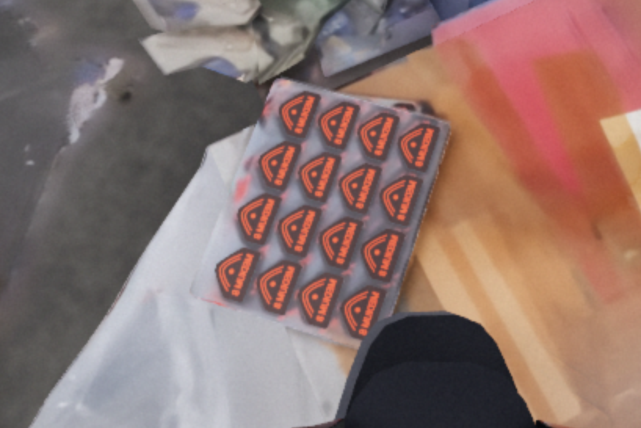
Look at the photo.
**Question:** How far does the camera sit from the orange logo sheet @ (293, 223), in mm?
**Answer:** 445 millimeters.

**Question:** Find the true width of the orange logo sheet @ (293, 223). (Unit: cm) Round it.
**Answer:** 13 centimeters.

